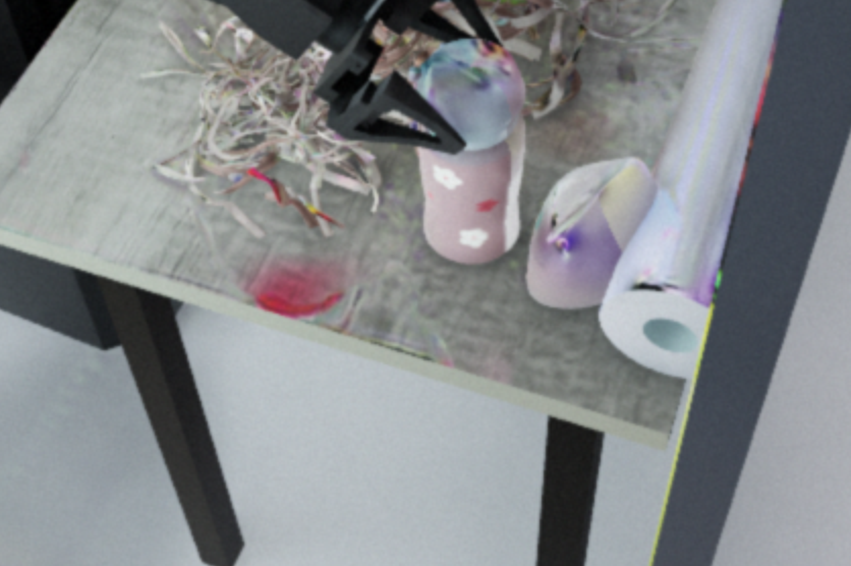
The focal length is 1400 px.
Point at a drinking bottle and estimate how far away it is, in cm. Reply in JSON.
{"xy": [463, 190], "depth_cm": 97.6}
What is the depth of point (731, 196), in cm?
95.9
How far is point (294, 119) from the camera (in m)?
1.093
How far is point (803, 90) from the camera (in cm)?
66.2
